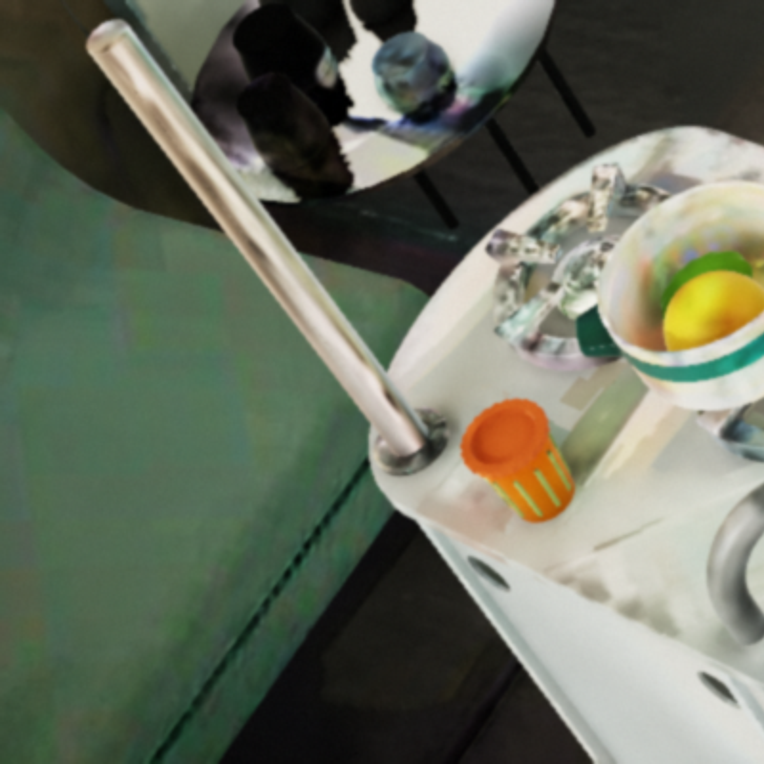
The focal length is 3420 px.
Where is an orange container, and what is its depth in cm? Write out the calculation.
Position in the image: (541, 501)
Endpoints: (509, 506), (566, 464)
Span in pixels = sqrt((566 - 509)^2 + (506 - 464)^2) = 71 px
Physical span ≈ 4.0 cm
Depth = focal length * physical span / span in pixels = 3420 * 4.0 / 71 = 192.7 cm
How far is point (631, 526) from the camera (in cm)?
187.1
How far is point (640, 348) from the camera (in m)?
1.827
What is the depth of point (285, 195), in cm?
356.3
